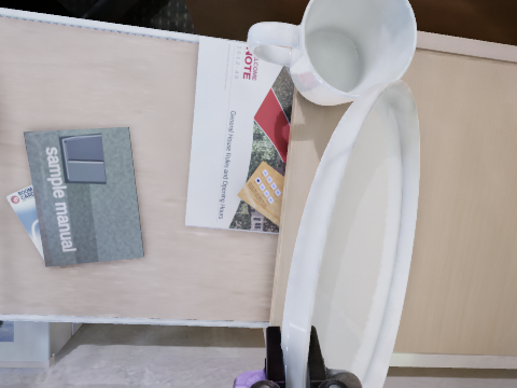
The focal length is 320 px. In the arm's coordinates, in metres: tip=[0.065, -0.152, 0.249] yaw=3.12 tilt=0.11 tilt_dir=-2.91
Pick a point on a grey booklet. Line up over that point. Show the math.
Grey booklet: at (83, 222)
Going straight down, the gripper lands at: (258, 226)
Offset right in the picture ~ -0.200 m
Offset up in the picture ~ 0.010 m
Picture right, in the arm's axes = (cos(yaw), sin(yaw)) = (cos(3.12), sin(3.12)) = (-1.000, 0.022)
Picture up, in the arm's axes = (-sin(yaw), cos(yaw)) = (-0.022, -1.000)
Move = offset right * picture right + offset up * picture up = -0.200 * (-1.000, 0.022) + 0.010 * (-0.022, -1.000) = (0.200, -0.014) m
New position = tip + move = (0.065, -0.152) + (0.200, -0.014) = (0.265, -0.166) m
Length of the move = sqrt(0.200**2 + (-0.014)**2) = 0.200 m
Lined up before the move (within 0.02 m)? 0.200 >= 0.02, so no
